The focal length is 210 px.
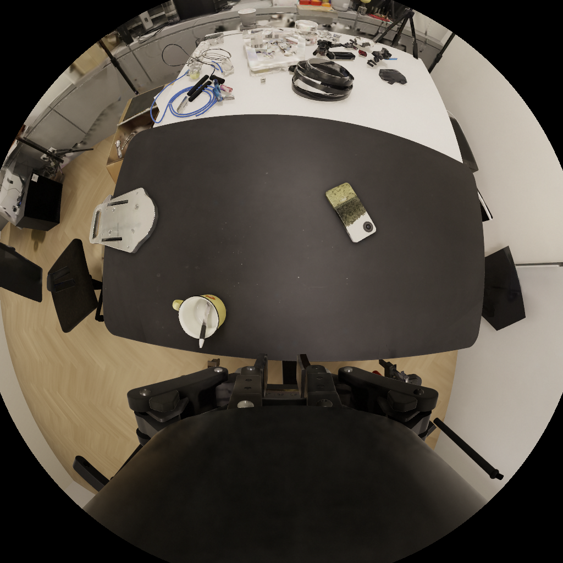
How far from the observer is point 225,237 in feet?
1.608

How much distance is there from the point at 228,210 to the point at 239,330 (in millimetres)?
300

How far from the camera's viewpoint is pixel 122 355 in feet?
4.017

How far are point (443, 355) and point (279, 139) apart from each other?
1836 millimetres

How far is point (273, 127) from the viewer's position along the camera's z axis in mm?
485

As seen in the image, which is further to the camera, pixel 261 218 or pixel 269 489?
pixel 261 218

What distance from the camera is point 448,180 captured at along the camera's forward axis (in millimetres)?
495

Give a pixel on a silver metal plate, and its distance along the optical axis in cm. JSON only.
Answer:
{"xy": [137, 225], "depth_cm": 46.7}

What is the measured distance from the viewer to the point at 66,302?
0.745 metres

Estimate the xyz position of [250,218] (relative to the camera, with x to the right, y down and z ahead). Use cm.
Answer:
(-7.6, -15.4, 49.0)

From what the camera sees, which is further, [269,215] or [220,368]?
[269,215]

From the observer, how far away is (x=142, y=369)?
122.9 centimetres

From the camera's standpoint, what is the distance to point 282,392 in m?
0.439

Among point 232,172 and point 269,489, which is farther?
point 232,172

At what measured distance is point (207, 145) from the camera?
1.585 feet

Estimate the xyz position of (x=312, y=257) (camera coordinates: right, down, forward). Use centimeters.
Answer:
(7.5, -5.9, 49.4)

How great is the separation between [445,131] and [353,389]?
1022 mm

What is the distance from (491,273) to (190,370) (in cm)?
214.9
